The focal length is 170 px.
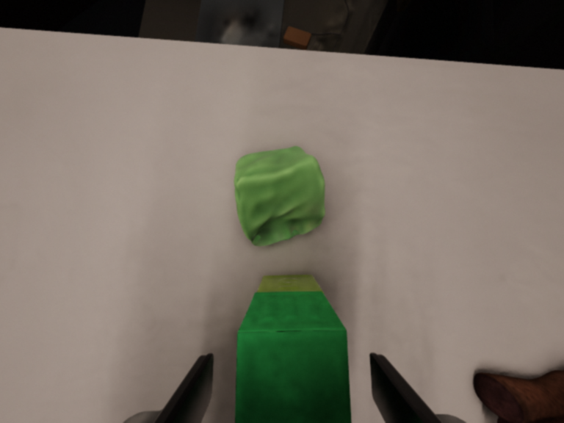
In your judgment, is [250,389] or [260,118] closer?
[250,389]

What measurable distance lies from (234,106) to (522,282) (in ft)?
1.262

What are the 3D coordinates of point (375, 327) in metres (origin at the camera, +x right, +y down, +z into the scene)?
(0.100, 0.125, 0.187)

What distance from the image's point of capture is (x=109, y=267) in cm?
19.3

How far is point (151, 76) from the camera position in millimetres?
218

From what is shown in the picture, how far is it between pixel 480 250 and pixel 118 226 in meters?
0.409

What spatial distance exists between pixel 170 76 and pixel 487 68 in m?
0.400

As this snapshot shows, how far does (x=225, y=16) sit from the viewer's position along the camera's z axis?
3.422 feet

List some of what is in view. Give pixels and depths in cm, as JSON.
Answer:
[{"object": "green triangular wedge", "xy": [264, 201], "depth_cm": 16.0}]

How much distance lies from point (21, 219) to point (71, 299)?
0.363 ft

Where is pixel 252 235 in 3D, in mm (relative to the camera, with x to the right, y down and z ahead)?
(-30, 25, 183)

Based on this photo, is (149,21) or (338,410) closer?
(338,410)

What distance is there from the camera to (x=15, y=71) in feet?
0.714

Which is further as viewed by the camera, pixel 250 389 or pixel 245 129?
pixel 245 129

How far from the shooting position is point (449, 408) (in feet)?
0.587

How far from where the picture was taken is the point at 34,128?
8.26 inches

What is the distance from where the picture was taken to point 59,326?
18.6 centimetres

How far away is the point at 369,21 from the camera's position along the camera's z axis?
1074 millimetres
